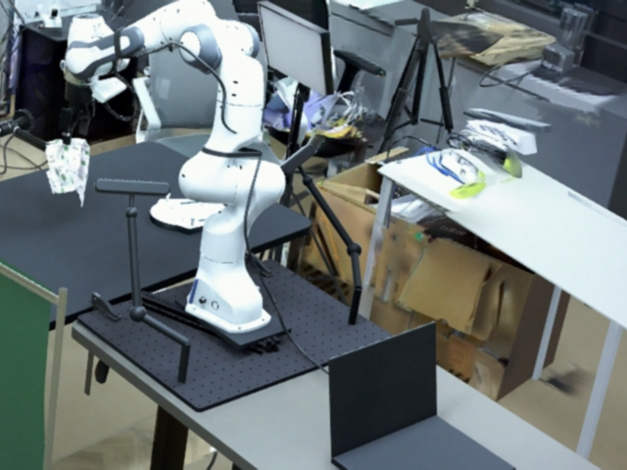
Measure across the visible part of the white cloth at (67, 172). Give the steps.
True size: about 10.7 cm
Endpoints: (47, 172), (87, 172)
Size in pixels = 87 - 47 = 40 px
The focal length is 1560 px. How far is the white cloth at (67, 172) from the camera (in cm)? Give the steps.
Distance = focal length * true size / size in pixels = 1560 * 10.7 / 40 = 417.3 cm
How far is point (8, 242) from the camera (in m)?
4.122
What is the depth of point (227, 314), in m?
3.788
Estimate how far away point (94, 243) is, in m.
4.185
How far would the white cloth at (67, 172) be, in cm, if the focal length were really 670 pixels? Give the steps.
Distance = focal length * true size / size in pixels = 670 * 10.7 / 40 = 179.2 cm
